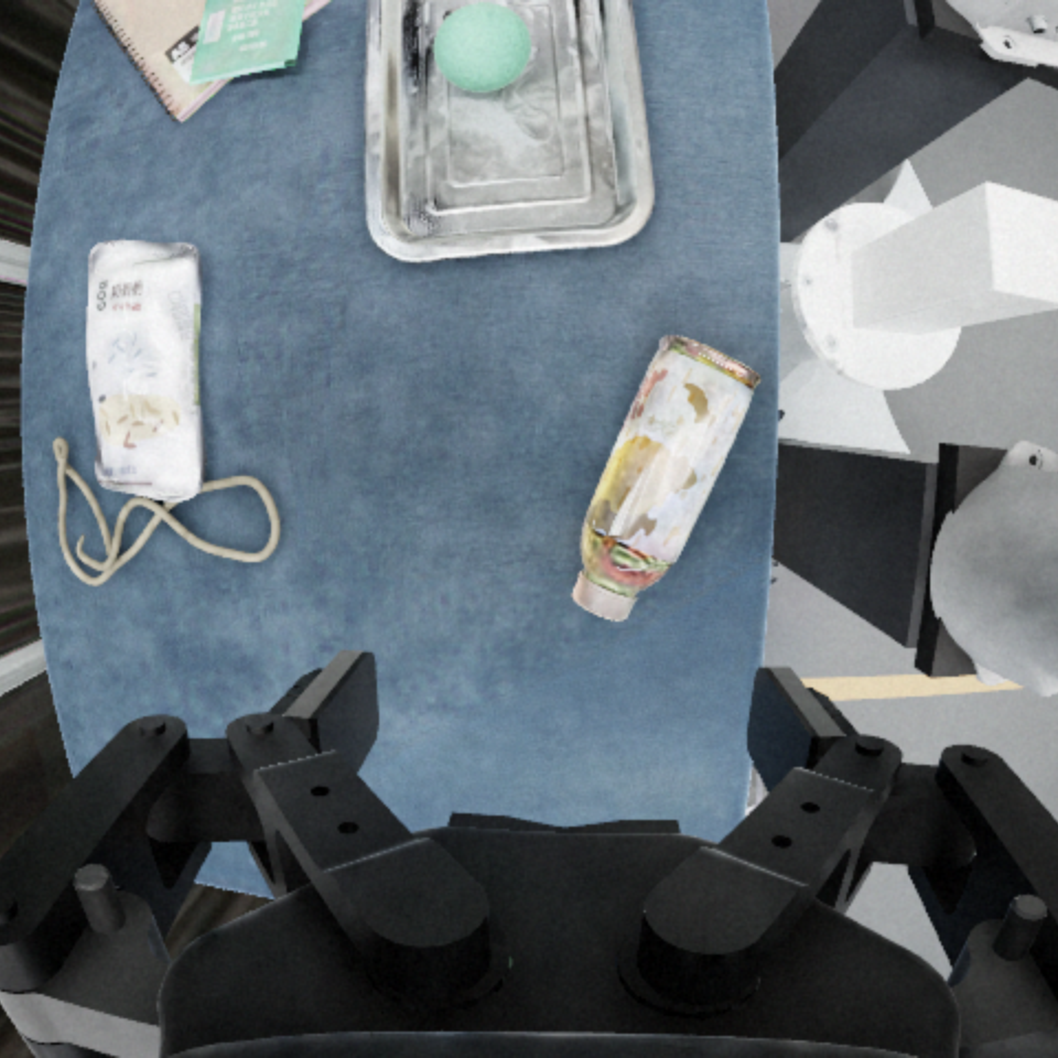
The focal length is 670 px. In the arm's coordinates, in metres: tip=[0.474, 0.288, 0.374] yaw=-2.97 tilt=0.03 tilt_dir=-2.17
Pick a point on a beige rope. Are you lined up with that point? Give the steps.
Beige rope: pixel (109, 565)
Where the gripper would land: (559, 516)
Offset right in the image ≈ -0.336 m
Offset up in the image ≈ -0.046 m
Image right, in the arm's axes = (cos(yaw), sin(yaw)) = (cos(-2.97), sin(-2.97)) = (-0.985, -0.171)
Image up, in the arm's axes = (-sin(yaw), cos(yaw)) = (0.171, -0.985)
Move = offset right × image right + offset up × image up = -0.336 × (-0.985, -0.171) + (-0.046) × (0.171, -0.985) = (0.323, 0.103) m
Target = tip + move = (0.474, 0.288) + (0.323, 0.103) = (0.797, 0.391) m
Distance to move = √(0.323² + 0.103²) = 0.339 m
Lined up (within 0.02 m)? 0.339 ≥ 0.02, so no
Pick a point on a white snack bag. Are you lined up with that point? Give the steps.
White snack bag: pixel (166, 457)
Where the gripper would land: (559, 516)
Offset right in the image ≈ -0.270 m
Offset up in the image ≈ 0.035 m
Image right, in the arm's axes = (cos(yaw), sin(yaw)) = (cos(-2.97), sin(-2.97)) = (-0.985, -0.171)
Image up, in the arm's axes = (-sin(yaw), cos(yaw)) = (0.171, -0.985)
Move = offset right × image right + offset up × image up = -0.270 × (-0.985, -0.171) + 0.035 × (0.171, -0.985) = (0.272, 0.012) m
Target = tip + move = (0.474, 0.288) + (0.272, 0.012) = (0.746, 0.300) m
Distance to move = √(0.272² + 0.012²) = 0.272 m
Lined up (within 0.02 m)? 0.272 ≥ 0.02, so no
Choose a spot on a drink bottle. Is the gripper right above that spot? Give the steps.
Drink bottle: pixel (675, 419)
Where the gripper would land: (559, 516)
Offset right in the image ≈ 0.062 m
Offset up in the image ≈ 0.064 m
Image right, in the arm's axes = (cos(yaw), sin(yaw)) = (cos(-2.97), sin(-2.97)) = (-0.985, -0.171)
Image up, in the arm's axes = (-sin(yaw), cos(yaw)) = (0.171, -0.985)
Move = offset right × image right + offset up × image up = 0.062 × (-0.985, -0.171) + 0.064 × (0.171, -0.985) = (-0.050, -0.074) m
Target = tip + move = (0.474, 0.288) + (-0.050, -0.074) = (0.424, 0.214) m
Distance to move = √((-0.050)² + (-0.074)²) = 0.089 m
Lined up (within 0.02 m)? 0.089 ≥ 0.02, so no
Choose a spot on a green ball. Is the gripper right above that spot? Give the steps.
Green ball: pixel (468, 36)
Where the gripper would land: (559, 516)
Offset right in the image ≈ -0.067 m
Offset up in the image ≈ 0.297 m
Image right, in the arm's axes = (cos(yaw), sin(yaw)) = (cos(-2.97), sin(-2.97)) = (-0.985, -0.171)
Image up, in the arm's axes = (-sin(yaw), cos(yaw)) = (0.171, -0.985)
Move = offset right × image right + offset up × image up = -0.067 × (-0.985, -0.171) + 0.297 × (0.171, -0.985) = (0.117, -0.281) m
Target = tip + move = (0.474, 0.288) + (0.117, -0.281) = (0.591, 0.007) m
Distance to move = √(0.117² + (-0.281)²) = 0.304 m
Lined up (within 0.02 m)? 0.304 ≥ 0.02, so no
